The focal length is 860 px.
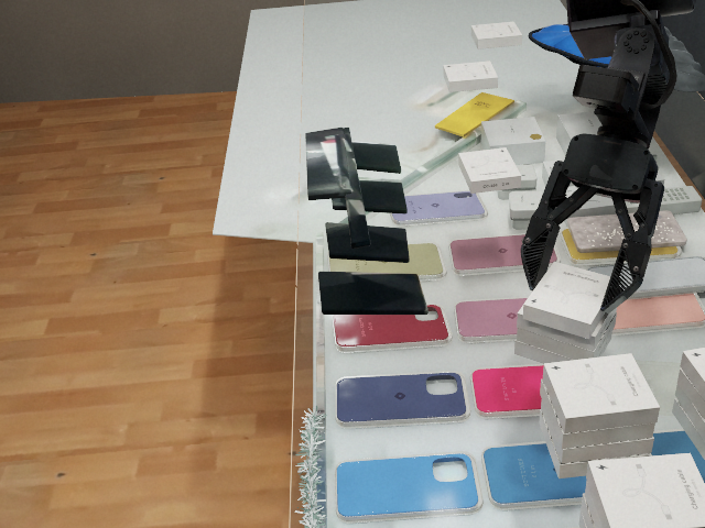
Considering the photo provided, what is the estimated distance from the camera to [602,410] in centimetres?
71.9

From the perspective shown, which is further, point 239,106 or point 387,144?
point 239,106

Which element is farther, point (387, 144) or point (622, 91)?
point (387, 144)

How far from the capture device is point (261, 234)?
1.412m

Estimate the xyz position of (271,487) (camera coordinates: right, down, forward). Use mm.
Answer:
(-188, 520, 2003)

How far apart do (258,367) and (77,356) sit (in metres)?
0.527

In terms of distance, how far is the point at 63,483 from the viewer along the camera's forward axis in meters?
2.059

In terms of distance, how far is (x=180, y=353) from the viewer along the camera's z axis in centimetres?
240.9

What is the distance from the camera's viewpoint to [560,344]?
854 millimetres

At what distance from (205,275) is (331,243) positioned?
1.715 m

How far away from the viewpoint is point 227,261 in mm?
2756

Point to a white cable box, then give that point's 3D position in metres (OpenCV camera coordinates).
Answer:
[554, 300], at (0.198, 0.036, 0.844)

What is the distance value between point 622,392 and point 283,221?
80.5cm

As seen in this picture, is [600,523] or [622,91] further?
[622,91]

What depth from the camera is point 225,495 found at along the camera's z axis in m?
1.994

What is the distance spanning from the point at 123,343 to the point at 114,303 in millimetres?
206

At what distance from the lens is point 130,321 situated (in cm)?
254.1

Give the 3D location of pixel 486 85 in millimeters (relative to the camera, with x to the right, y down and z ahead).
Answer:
(218, -292, 1406)
